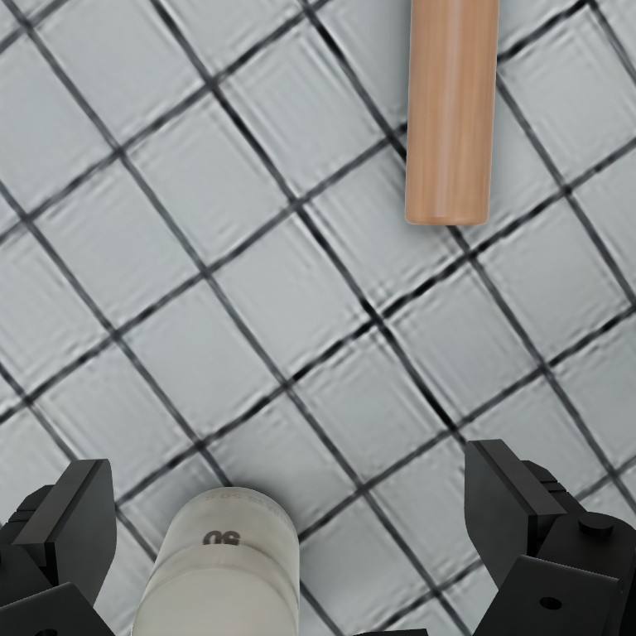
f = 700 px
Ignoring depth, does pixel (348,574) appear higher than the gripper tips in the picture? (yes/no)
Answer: No.
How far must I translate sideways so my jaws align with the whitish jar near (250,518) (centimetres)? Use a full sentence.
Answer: The horizontal offset in the image from the tool tip to the whitish jar near (250,518) is 1 centimetre left.
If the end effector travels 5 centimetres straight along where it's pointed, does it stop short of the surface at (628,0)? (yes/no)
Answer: yes
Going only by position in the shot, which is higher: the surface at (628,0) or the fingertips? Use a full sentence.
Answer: The surface at (628,0) is higher in the shot.
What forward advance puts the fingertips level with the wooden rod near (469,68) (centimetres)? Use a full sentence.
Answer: Measured along the approach axis, the fingertips are short of the wooden rod near (469,68) by 6 centimetres.
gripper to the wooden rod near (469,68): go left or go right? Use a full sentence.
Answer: To center on the wooden rod near (469,68), the arm must translate right.
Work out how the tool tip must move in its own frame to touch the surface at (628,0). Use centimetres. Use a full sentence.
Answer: In the gripper's own frame, the offset from the fingertips to the surface at (628,0) is 11 centimetres right, 12 centimetres up and 9 centimetres forward.
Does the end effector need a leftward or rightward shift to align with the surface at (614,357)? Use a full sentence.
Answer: The side of the gripper that the surface at (614,357) is on is the right.
